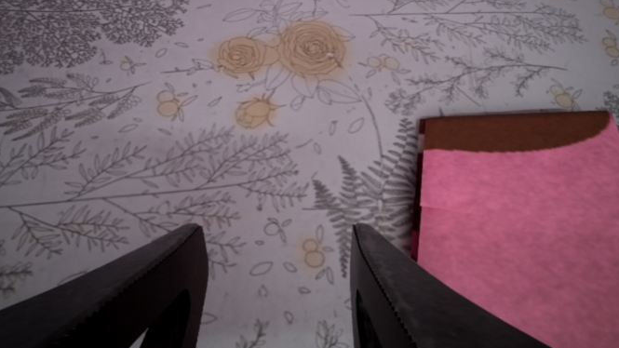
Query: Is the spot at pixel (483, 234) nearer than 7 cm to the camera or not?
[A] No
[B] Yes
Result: A
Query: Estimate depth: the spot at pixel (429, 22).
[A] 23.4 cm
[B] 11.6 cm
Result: A
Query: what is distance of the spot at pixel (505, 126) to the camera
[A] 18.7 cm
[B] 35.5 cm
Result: A
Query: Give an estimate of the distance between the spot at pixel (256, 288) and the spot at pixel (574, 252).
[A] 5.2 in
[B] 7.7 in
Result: A
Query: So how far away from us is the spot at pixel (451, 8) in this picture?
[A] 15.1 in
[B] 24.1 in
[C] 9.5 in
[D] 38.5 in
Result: C
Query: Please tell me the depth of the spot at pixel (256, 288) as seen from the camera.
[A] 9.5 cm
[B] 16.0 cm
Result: B
